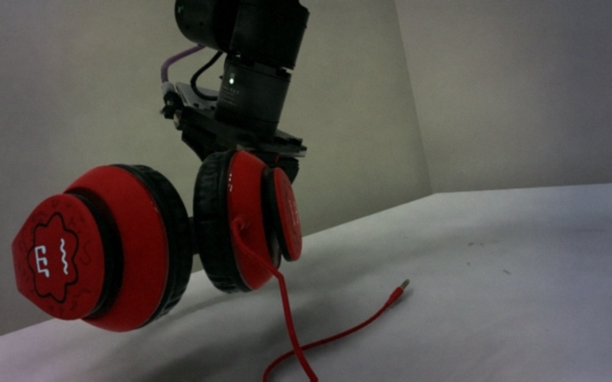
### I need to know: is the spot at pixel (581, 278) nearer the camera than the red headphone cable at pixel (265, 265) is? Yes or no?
No

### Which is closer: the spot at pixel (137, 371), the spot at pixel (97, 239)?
spot at pixel (97, 239)

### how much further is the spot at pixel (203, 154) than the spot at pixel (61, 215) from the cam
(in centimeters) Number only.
16.9

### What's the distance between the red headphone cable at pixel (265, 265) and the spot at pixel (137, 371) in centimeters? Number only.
15.8

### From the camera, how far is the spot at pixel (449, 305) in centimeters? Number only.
24.5

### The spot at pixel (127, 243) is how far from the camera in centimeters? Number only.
16.7

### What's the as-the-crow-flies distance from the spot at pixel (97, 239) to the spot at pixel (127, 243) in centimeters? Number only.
1.3

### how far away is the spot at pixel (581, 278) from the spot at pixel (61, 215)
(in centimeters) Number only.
30.8

